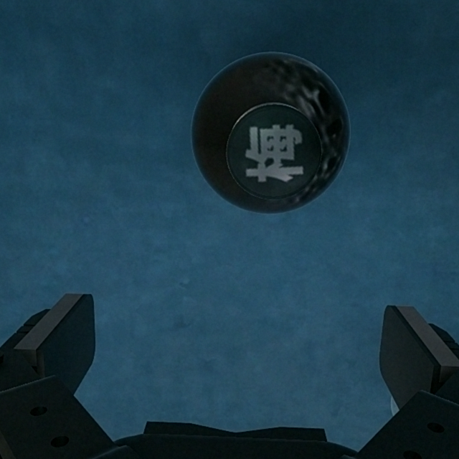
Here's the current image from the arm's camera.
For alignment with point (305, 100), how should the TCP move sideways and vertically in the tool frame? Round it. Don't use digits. Two centimetres to the right, seven centimetres up
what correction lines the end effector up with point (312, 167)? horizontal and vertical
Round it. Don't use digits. Two centimetres to the right, five centimetres up
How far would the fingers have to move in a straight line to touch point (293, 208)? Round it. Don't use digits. Six centimetres
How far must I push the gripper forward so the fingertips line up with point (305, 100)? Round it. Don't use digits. Four centimetres
